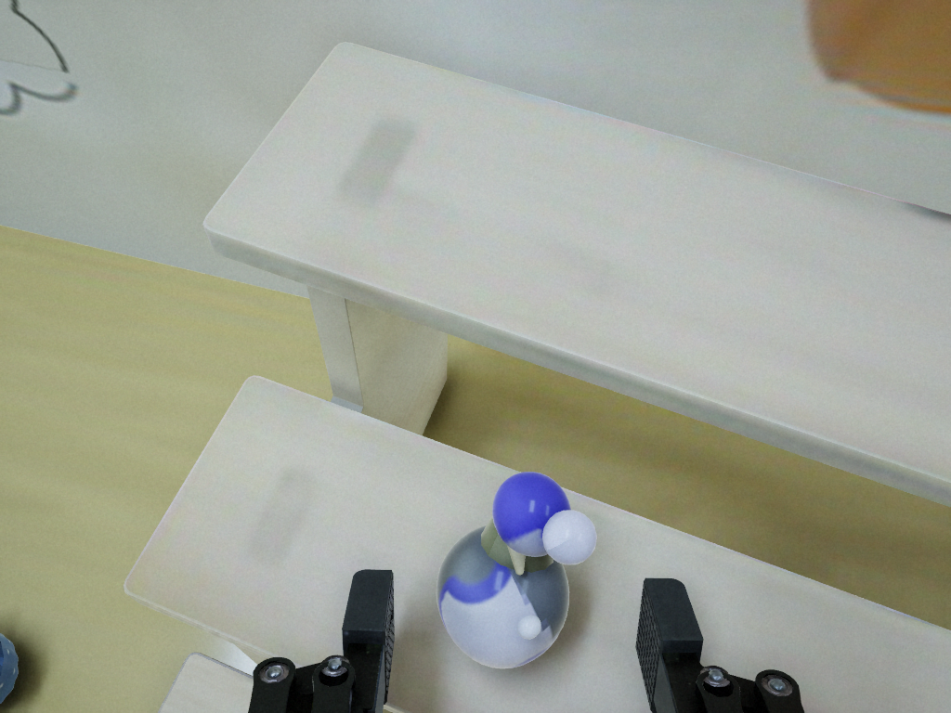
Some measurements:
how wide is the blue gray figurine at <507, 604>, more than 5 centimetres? No
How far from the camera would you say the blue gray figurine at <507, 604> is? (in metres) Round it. 0.16
